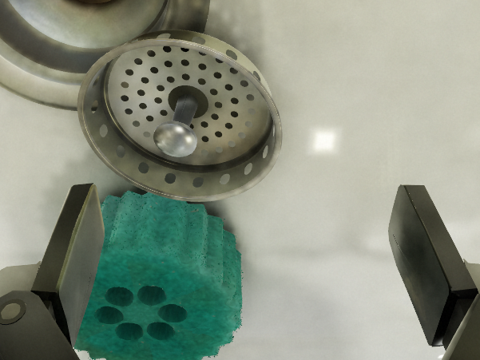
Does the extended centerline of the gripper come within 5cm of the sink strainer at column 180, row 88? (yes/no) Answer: yes
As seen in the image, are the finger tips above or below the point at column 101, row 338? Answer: above
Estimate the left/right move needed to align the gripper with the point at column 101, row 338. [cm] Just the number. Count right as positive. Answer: -7.0
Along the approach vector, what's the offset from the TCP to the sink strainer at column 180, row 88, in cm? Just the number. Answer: 5.9
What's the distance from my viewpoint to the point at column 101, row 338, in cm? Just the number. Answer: 25.1
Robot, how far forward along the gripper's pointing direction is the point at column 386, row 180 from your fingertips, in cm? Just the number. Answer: 6.9
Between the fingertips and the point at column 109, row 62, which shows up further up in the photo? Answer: the point at column 109, row 62
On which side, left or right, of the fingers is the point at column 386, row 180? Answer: right
